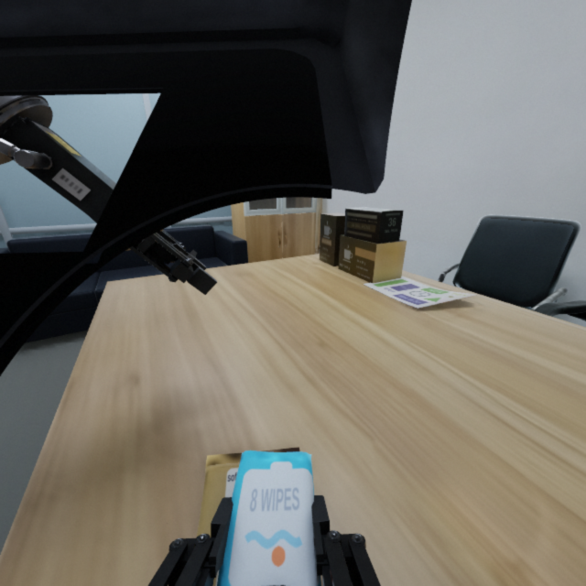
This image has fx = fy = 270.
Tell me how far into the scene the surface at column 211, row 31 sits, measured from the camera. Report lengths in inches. 1.1 in
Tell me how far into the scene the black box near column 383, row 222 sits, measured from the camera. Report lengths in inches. 24.4 in
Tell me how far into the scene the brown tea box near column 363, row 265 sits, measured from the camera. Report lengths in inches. 27.0 in
